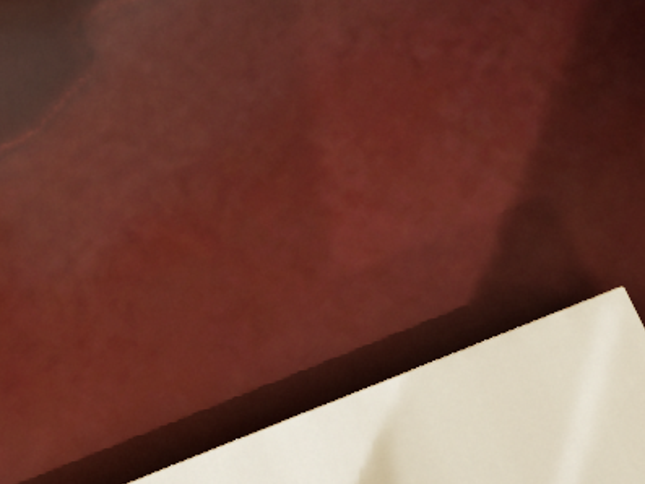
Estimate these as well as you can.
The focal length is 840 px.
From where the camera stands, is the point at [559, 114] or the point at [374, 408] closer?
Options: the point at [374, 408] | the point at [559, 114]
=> the point at [374, 408]
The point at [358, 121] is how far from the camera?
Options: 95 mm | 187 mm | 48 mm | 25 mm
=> 187 mm
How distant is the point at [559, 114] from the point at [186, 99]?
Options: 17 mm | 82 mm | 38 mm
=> 82 mm
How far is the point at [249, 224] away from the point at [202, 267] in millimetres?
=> 14 mm
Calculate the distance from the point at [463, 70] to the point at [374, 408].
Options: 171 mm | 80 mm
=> 80 mm
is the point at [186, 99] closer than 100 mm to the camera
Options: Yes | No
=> No
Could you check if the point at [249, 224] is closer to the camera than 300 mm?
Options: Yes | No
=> Yes
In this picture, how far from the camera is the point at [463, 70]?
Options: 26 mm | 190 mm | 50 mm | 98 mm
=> 190 mm
